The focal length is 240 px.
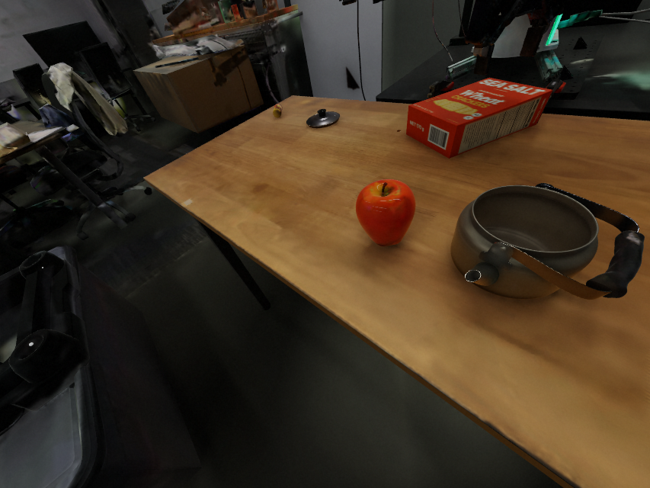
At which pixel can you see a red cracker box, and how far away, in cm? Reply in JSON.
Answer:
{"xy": [486, 121], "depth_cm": 42.7}

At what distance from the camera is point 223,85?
5.616ft

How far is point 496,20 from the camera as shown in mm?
351

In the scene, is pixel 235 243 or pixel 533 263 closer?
pixel 533 263

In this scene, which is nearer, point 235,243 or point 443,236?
point 443,236

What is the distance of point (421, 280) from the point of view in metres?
0.293

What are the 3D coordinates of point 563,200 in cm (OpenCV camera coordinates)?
(24.1, -4.3, 25.4)

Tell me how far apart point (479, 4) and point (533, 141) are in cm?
24.4

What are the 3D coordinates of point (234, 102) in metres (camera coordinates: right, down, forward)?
(-0.722, -1.097, 1.816)

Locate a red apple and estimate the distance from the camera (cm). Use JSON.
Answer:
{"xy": [387, 202], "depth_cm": 27.3}

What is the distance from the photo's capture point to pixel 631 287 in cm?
25.4

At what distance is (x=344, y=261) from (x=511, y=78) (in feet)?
2.251

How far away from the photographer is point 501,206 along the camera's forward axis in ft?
0.997

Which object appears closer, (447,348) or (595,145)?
(447,348)

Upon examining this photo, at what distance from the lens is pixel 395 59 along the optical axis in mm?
1851

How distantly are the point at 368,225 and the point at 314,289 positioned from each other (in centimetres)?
10.7

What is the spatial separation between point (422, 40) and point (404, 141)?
172.8 cm

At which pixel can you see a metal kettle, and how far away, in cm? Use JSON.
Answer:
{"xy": [559, 235], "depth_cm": 27.7}

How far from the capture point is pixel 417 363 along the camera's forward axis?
0.234m

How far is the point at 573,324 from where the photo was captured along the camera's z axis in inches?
9.38

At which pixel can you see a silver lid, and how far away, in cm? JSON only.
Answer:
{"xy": [321, 120], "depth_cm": 64.8}
